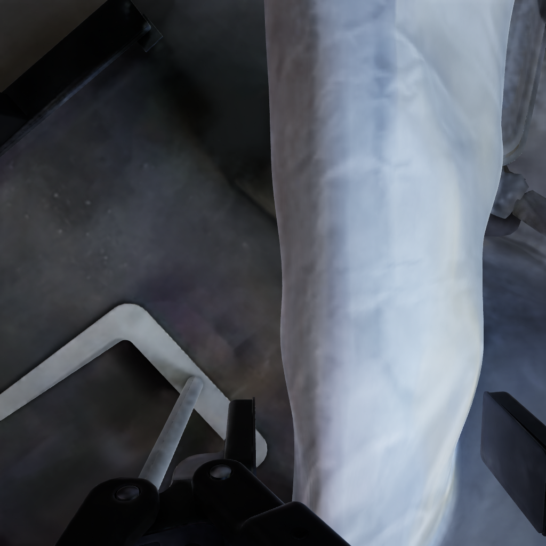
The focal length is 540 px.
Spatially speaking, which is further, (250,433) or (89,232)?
(89,232)

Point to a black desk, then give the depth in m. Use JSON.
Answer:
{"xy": [63, 64], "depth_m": 0.819}

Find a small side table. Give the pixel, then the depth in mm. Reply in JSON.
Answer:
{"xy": [187, 373], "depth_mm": 981}

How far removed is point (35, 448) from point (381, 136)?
1034mm

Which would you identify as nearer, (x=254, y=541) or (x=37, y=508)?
(x=254, y=541)

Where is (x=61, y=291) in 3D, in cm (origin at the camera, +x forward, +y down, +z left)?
(95.7, 3.3, 37.6)

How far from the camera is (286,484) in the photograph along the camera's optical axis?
1.030 m

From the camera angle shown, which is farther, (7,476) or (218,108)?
(7,476)

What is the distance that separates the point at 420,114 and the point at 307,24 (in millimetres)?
47

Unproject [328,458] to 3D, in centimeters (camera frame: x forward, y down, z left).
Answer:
(19.6, 6.8, -2.0)

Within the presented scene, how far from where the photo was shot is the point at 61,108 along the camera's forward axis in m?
0.900

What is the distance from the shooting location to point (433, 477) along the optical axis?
20.8cm

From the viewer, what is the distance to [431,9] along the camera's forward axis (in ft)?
0.582

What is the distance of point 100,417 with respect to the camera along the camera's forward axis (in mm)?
1002

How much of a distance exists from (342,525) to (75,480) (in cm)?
96.6

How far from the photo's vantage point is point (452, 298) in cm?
20.2

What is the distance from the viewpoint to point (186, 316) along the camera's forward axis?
0.968 metres

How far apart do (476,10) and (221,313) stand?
80.8 centimetres

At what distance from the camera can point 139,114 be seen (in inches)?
35.56
